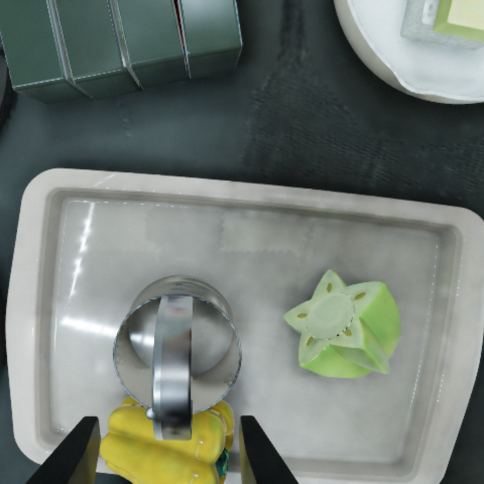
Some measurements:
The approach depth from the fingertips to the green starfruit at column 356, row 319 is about 53 mm.
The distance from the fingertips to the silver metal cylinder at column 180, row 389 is 13 mm.
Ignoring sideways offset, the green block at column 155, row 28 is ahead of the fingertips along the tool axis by 83 mm.
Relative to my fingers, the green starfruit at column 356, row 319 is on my right.
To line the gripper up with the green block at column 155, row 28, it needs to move 7 mm left.
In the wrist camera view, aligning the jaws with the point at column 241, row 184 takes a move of 28 mm right and 50 mm up.
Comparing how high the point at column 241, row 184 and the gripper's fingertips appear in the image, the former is higher.
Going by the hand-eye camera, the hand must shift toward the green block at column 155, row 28 up.
